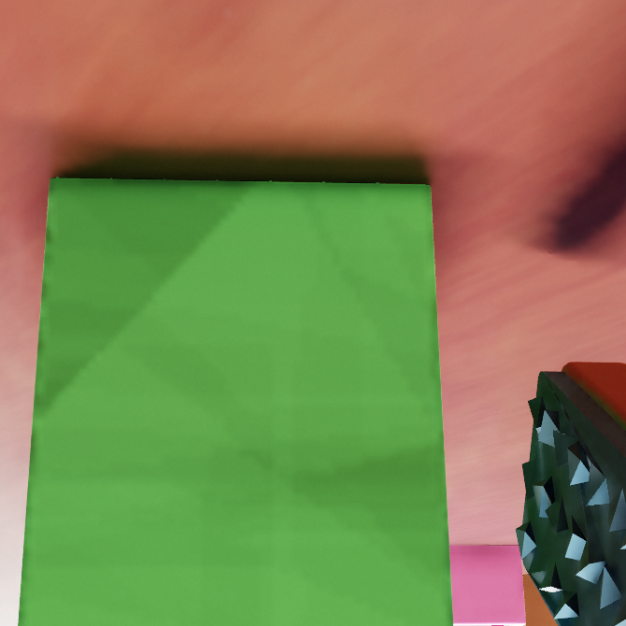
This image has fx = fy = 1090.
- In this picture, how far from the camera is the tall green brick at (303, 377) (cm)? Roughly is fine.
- The camera is 8 centimetres from the tall green brick at (303, 377).
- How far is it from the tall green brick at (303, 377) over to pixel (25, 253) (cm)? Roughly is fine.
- It's about 3 centimetres.
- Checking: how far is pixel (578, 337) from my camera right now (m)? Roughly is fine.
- The depth is 0.13 metres.
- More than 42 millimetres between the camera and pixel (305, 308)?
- Yes.
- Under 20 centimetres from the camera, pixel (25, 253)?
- Yes.
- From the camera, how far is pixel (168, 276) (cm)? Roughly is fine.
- Around 9 centimetres.
